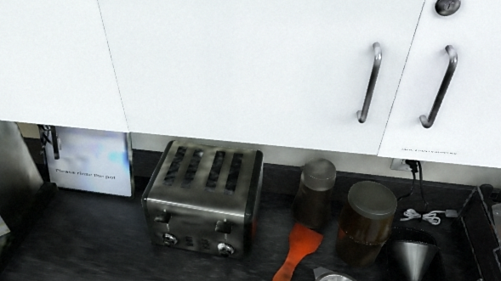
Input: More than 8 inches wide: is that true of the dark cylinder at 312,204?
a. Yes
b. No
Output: b
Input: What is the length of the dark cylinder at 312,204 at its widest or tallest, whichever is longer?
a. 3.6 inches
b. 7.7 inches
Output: b
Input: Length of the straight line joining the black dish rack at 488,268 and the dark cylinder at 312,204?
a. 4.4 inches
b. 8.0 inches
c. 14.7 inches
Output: c
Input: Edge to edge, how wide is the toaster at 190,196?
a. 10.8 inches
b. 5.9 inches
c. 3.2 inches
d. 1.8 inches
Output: a
